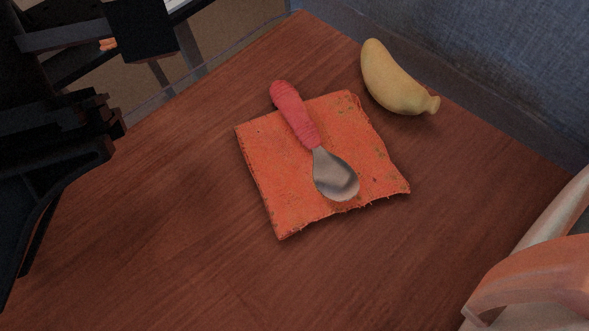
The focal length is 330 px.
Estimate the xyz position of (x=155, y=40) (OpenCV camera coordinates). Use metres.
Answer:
(-0.063, -0.057, 0.150)

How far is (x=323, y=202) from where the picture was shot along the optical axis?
24.2 cm

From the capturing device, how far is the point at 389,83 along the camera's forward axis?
0.263 metres

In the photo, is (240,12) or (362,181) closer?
(362,181)

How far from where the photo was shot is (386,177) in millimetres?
249

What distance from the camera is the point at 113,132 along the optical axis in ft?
0.703

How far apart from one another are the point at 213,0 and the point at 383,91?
0.835 ft

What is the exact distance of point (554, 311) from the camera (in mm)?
129

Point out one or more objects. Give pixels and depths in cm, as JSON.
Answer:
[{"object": "yellow banana", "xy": [376, 73], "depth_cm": 27.3}, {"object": "spoon", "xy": [341, 174], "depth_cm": 25.1}]

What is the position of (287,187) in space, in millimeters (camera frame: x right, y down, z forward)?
(-5, 17, 249)

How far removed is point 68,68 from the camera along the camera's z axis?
34.8cm

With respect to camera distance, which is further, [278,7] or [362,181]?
[278,7]

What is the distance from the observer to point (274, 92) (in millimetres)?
285

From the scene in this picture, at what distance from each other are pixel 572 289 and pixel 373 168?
0.157 m

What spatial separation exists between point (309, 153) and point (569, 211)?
0.173m

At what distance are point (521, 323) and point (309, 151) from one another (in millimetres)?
168

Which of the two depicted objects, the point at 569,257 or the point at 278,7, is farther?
the point at 278,7

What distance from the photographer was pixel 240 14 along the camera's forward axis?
4.800 feet
